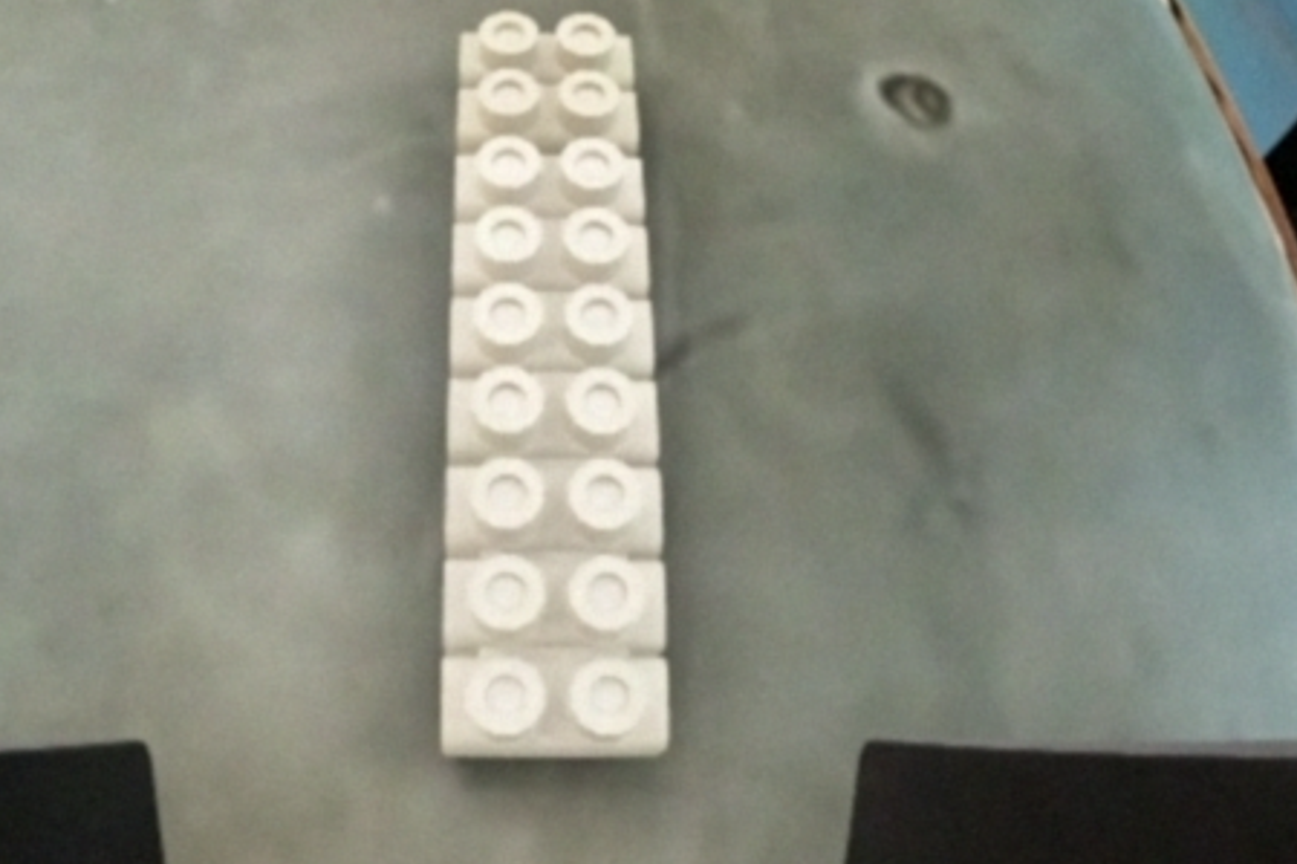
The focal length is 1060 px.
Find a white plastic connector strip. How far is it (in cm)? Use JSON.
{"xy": [518, 585], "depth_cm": 11.1}
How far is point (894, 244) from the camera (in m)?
0.14
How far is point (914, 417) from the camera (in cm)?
13.2
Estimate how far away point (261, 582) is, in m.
0.12
